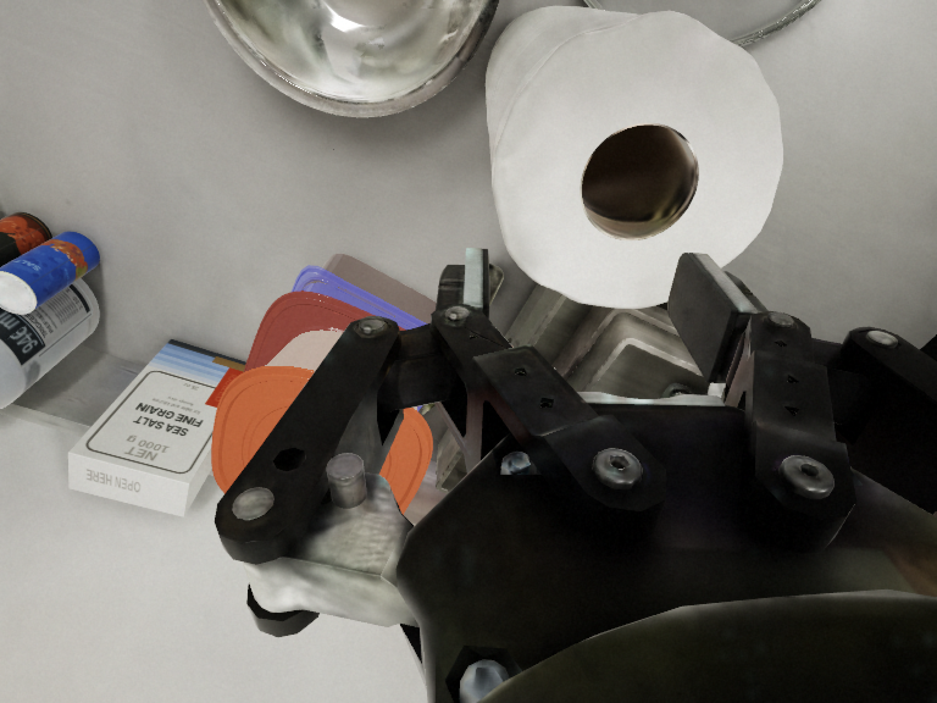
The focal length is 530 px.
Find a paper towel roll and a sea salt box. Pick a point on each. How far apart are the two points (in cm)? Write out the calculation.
Paper towel roll: pixel (593, 105), depth ≈ 17.8 cm
Sea salt box: pixel (160, 431), depth ≈ 47.7 cm
Gap in the image plane ≈ 35.6 cm
Depth gap = 47.7 − 17.8 = 29.9 cm
Total distance = √(gap in the image plane² + depth gap²) = √(35.6² + 29.9²) = 46.5 cm
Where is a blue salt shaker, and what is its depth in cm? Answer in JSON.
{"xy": [34, 278], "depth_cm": 44.3}
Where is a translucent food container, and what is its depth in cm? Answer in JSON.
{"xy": [348, 270], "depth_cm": 47.9}
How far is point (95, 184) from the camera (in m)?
0.480
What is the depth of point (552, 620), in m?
0.063
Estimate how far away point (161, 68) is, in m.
0.426
